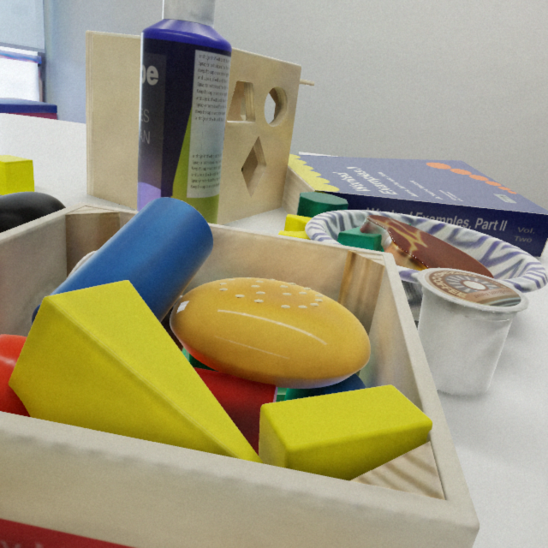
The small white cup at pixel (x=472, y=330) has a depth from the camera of 19.9 centimetres.
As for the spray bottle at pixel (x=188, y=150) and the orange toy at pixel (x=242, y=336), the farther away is the spray bottle.
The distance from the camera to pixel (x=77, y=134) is 82.4 centimetres.
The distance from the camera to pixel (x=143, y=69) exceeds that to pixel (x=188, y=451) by 18.1 centimetres.
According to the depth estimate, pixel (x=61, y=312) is 8.9 centimetres from the camera.
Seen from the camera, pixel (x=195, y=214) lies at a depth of 16.4 centimetres.
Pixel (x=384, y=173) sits 50.9 centimetres from the camera.
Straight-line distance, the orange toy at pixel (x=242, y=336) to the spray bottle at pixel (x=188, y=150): 16.0 centimetres.
